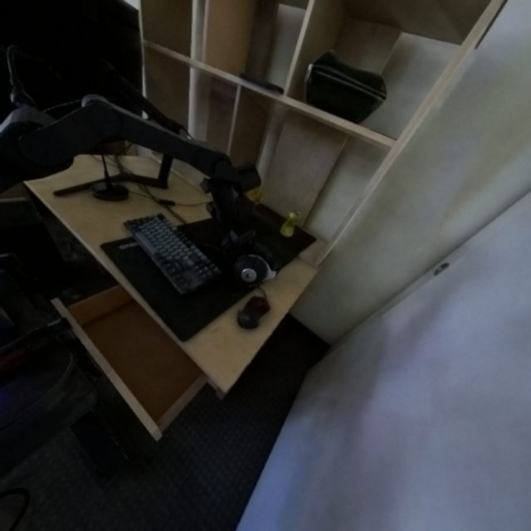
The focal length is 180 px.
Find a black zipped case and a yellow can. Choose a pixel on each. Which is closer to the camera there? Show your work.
Black zipped case: pixel (358, 88), depth ≈ 50.8 cm
Yellow can: pixel (296, 217), depth ≈ 80.1 cm
Comparison: 50.8 < 80.1
Answer: black zipped case
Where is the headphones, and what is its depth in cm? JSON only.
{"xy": [259, 267], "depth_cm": 53.9}
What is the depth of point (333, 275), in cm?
107.2
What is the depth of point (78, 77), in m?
0.545
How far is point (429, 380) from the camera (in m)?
0.386
